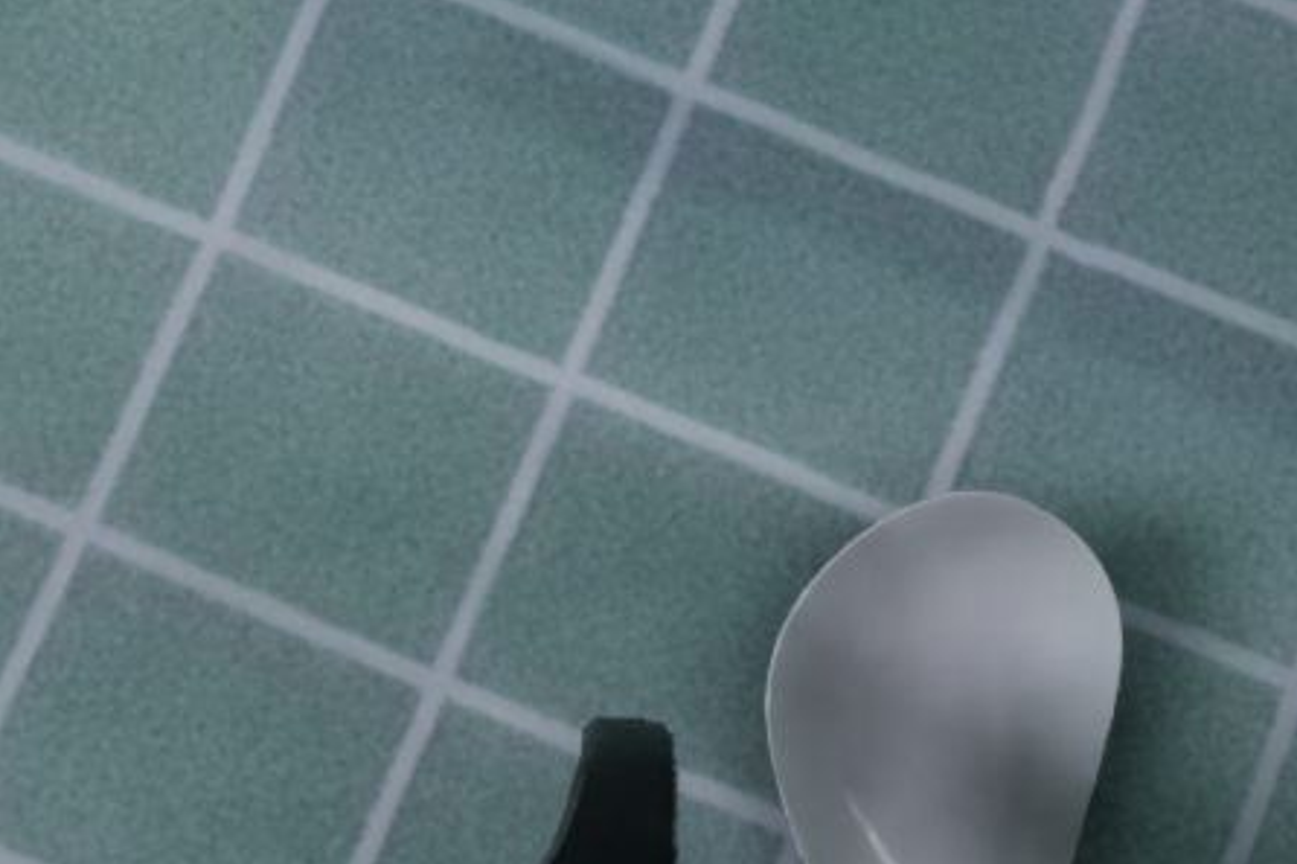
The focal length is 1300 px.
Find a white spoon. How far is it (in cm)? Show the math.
Location: (958, 752)
Endpoints: (774, 766), (1081, 824)
Span in pixels = √((1081 - 774)² + (824 - 766)²) = 312 px
Actual span ≈ 3.6 cm
Distance from the camera = focal length × actual span / span in pixels = 1300 × 3.6 / 312 = 15.0 cm
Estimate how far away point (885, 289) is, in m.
0.16
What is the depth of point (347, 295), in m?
0.16
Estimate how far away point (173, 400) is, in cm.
15.9
